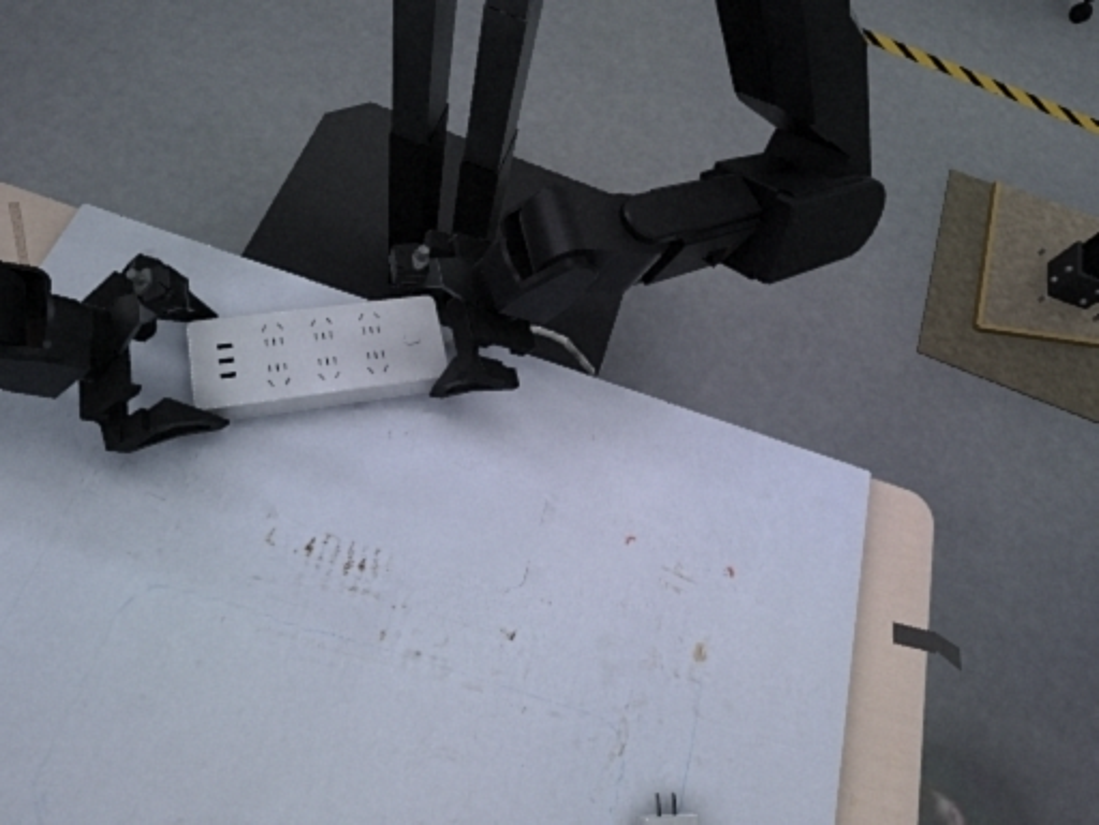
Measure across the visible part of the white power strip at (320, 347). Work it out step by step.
Physical size ≈ 9.0 cm
Opposite edges: (316, 307), (327, 405)
Apparent size = √((327 - 316)² + (405 - 307)²) = 99 px
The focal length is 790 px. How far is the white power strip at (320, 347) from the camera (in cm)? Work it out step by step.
Distance from the camera = focal length × physical size / apparent size = 790 × 9.0 / 99 = 71.8 cm
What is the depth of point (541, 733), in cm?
62.8
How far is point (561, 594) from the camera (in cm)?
67.4
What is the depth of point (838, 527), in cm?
74.8
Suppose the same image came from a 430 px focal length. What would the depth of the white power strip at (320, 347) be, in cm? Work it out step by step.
Distance from the camera = focal length × physical size / apparent size = 430 × 9.0 / 99 = 39.1 cm
